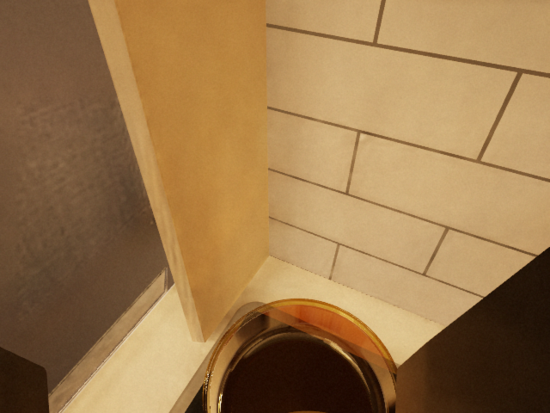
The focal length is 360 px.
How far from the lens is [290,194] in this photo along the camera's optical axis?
0.680ft

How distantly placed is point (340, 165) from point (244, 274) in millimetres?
91

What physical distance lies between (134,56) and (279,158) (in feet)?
0.34

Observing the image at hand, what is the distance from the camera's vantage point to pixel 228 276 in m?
0.20

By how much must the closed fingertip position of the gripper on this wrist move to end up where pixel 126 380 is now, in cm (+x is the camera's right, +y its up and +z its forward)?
(-6.6, -5.2, 11.3)

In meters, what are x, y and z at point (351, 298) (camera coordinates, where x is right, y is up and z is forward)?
(0.048, -0.058, 0.228)

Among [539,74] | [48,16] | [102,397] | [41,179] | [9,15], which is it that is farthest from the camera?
[41,179]

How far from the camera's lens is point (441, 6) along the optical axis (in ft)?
0.40

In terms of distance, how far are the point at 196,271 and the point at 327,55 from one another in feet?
0.36

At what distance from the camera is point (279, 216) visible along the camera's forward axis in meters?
0.22

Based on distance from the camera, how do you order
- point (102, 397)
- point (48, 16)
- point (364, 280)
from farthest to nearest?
point (48, 16) → point (364, 280) → point (102, 397)

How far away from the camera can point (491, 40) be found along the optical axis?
4.76 inches

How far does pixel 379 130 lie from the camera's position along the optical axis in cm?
15.9

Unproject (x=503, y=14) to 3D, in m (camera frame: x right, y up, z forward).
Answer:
(0.072, 0.061, 0.115)

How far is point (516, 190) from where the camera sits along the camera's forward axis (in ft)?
0.48

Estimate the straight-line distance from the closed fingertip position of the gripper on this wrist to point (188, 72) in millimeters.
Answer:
96

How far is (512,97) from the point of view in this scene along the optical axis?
128 mm

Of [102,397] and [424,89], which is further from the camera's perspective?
[102,397]

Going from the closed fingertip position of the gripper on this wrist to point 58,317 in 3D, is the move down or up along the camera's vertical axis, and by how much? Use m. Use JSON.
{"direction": "down", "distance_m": 0.068}

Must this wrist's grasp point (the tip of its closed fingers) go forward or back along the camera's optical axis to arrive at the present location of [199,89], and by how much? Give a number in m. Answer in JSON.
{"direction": "forward", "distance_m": 0.053}

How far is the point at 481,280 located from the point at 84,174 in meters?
0.32

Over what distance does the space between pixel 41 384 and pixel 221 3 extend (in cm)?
12.0

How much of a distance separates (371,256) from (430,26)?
12.2 cm

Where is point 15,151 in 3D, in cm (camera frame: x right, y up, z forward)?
(-19.5, 4.1, 27.4)

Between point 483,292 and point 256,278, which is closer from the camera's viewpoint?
point 483,292

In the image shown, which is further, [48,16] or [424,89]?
[48,16]

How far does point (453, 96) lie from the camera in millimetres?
137
